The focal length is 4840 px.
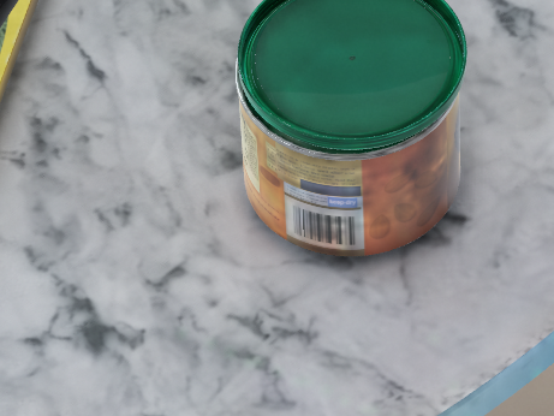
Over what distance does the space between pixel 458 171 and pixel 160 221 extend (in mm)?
116

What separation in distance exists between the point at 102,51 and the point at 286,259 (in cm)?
12.9

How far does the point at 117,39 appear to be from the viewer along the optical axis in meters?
1.921

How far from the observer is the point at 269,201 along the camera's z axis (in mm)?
1841

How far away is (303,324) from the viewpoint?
1.828 meters

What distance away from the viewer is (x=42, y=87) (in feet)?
6.256

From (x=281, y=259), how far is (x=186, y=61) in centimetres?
10.7

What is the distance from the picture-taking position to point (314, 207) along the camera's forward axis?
182.5cm

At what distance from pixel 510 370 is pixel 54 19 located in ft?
0.822

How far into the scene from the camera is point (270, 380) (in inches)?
71.35

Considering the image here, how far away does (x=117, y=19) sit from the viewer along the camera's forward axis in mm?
1927

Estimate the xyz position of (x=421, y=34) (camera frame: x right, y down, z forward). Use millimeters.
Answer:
(54, -66, 1828)

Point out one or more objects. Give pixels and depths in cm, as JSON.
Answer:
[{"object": "food can", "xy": [379, 85], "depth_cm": 181.3}]

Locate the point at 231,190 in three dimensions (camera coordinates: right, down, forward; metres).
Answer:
(-0.018, -0.007, 1.870)

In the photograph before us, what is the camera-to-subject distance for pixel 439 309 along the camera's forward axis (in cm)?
183.0
